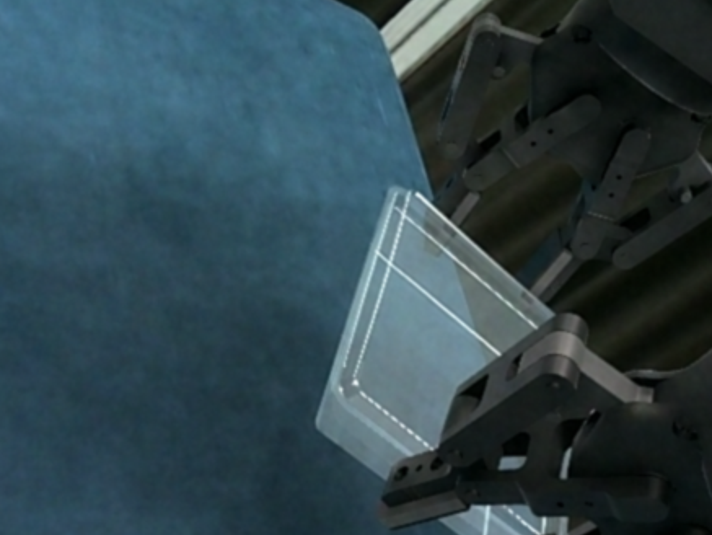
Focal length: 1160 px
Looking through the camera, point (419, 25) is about eighty-five centimetres away.
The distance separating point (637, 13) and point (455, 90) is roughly eleven centimetres.
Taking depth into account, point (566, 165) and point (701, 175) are twenty-five centimetres apart.
